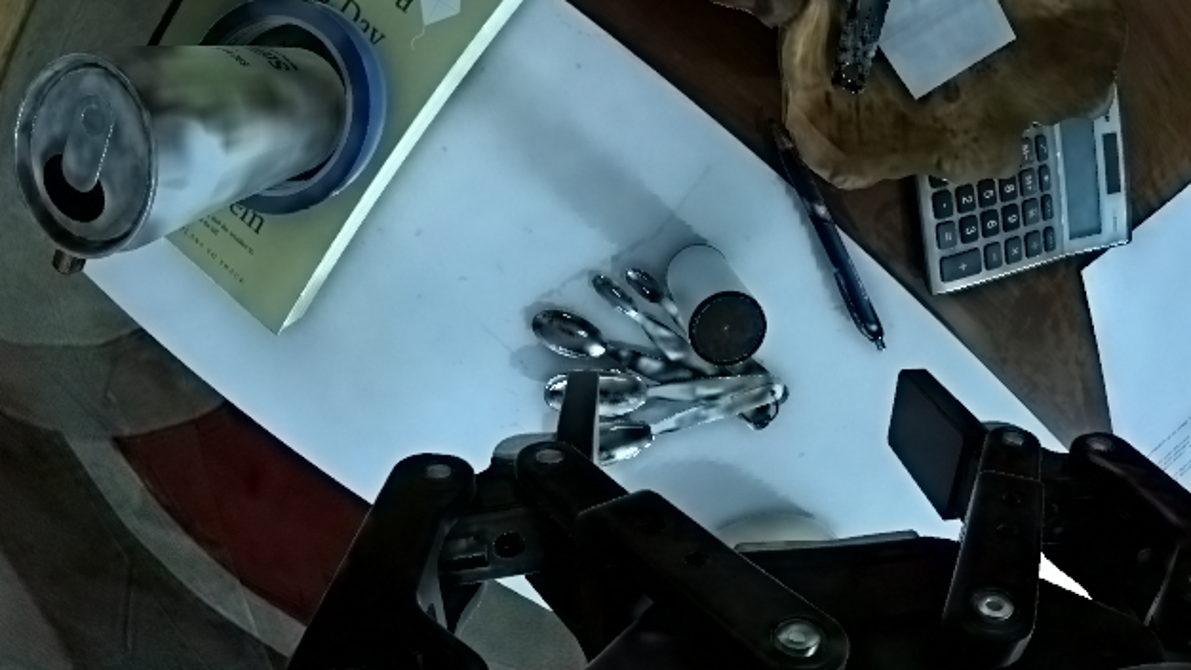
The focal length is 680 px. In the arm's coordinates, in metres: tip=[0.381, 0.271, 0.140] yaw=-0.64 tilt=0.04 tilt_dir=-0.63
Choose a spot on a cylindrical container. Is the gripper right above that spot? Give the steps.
Cylindrical container: pixel (716, 292)
Going straight down, the gripper lands at: (667, 237)
Error right in the picture: about 0.010 m
Error up in the picture: about -0.004 m
Picture right, in the arm's axes = (cos(yaw), sin(yaw)) = (cos(-0.64), sin(-0.64)) = (0.802, -0.597)
Picture up, in the arm's axes = (-sin(yaw), cos(yaw)) = (0.597, 0.802)
Move = error right * picture right + error up * picture up = 0.010 * (0.802, -0.597) + (-0.004) * (0.597, 0.802) = (0.006, -0.009) m
New position = tip + move = (0.381, 0.271) + (0.006, -0.009) = (0.387, 0.262) m
Distance to move = sqrt(0.006^2 + (-0.009)^2) = 0.011 m
Lined up (within 0.02 m)? 0.011 < 0.02, so yes
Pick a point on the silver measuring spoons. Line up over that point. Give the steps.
Silver measuring spoons: pixel (623, 398)
Going straight down, the gripper lands at: (667, 237)
Error right in the picture: about -0.021 m
Error up in the picture: about -0.086 m
Picture right, in the arm's axes = (cos(yaw), sin(yaw)) = (cos(-0.64), sin(-0.64)) = (0.802, -0.597)
Picture up, in the arm's axes = (-sin(yaw), cos(yaw)) = (0.597, 0.802)
Move = error right * picture right + error up * picture up = -0.021 * (0.802, -0.597) + (-0.086) * (0.597, 0.802) = (-0.068, -0.056) m
New position = tip + move = (0.381, 0.271) + (-0.068, -0.056) = (0.313, 0.215) m
Distance to move = sqrt((-0.068)^2 + (-0.056)^2) = 0.088 m
Lined up already (within 0.02 m)? 0.088 >= 0.02, so no
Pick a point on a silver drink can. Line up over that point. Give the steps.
Silver drink can: pixel (202, 141)
Going straight down, the gripper lands at: (667, 237)
Error right in the picture: about -0.145 m
Error up in the picture: about 0.062 m
Picture right, in the arm's axes = (cos(yaw), sin(yaw)) = (cos(-0.64), sin(-0.64)) = (0.802, -0.597)
Picture up, in the arm's axes = (-sin(yaw), cos(yaw)) = (0.597, 0.802)
Move = error right * picture right + error up * picture up = -0.145 * (0.802, -0.597) + 0.062 * (0.597, 0.802) = (-0.079, 0.136) m
New position = tip + move = (0.381, 0.271) + (-0.079, 0.136) = (0.302, 0.407) m
Distance to move = sqrt((-0.079)^2 + 0.136^2) = 0.157 m
Lined up already (within 0.02 m)? 0.157 >= 0.02, so no
